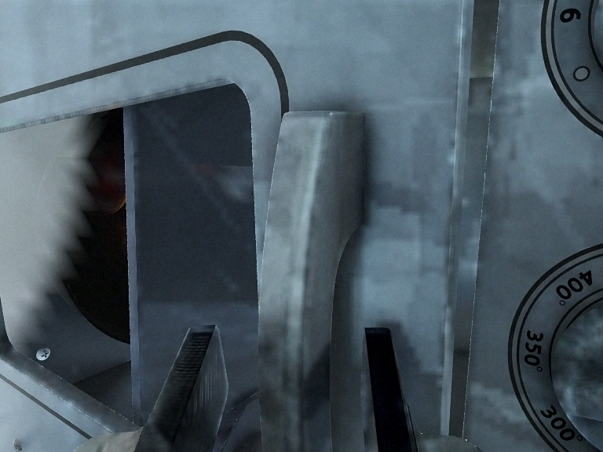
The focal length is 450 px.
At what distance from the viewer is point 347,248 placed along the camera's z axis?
0.377 feet

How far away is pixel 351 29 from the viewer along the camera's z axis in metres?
0.103

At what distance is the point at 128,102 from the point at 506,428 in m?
0.150

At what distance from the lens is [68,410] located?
0.214 m

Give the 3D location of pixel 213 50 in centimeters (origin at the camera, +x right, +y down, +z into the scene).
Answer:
(-2.4, -4.9, 12.7)

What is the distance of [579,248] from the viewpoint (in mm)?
98

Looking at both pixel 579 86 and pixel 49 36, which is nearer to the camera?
pixel 579 86

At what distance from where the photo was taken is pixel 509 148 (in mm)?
104

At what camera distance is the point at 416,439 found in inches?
3.03

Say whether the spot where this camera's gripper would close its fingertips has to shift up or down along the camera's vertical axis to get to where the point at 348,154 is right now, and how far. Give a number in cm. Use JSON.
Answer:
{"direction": "up", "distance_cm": 4.7}

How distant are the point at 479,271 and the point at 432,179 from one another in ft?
0.095

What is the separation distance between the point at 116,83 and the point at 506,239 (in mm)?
129

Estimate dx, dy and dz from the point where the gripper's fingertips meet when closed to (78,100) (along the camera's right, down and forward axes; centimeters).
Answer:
(-7.7, -7.5, 5.7)

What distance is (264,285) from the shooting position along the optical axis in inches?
3.82

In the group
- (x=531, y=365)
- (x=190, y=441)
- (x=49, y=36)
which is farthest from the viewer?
(x=49, y=36)

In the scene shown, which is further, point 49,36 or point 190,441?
point 49,36

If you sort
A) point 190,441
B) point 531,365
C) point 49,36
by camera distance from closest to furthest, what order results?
point 190,441 < point 531,365 < point 49,36

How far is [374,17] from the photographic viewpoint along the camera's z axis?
10.0cm

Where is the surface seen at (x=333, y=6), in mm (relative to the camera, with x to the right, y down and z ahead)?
(8, -51, 105)

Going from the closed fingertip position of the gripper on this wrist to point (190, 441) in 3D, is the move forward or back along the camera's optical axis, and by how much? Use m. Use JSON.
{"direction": "back", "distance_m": 0.024}

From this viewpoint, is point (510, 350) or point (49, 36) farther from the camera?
point (49, 36)

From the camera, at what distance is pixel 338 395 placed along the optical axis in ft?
0.412

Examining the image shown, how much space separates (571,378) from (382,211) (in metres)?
0.053

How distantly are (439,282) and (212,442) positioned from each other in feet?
0.199

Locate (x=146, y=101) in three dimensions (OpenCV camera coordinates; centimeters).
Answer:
(-5.2, -4.2, 15.8)

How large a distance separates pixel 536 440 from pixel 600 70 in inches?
3.41

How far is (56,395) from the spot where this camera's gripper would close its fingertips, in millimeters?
163
